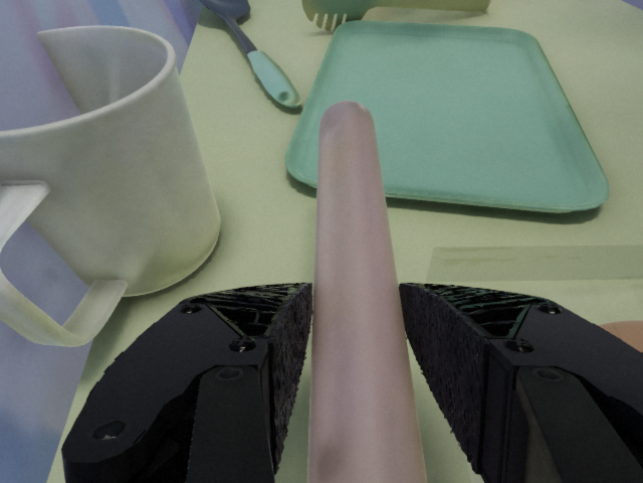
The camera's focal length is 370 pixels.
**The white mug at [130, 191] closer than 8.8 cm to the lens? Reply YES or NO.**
NO

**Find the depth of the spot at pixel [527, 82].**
35.5 cm

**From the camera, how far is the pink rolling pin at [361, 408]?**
9.1 cm

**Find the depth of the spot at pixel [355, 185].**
14.6 cm

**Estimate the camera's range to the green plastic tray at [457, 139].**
29.4 cm

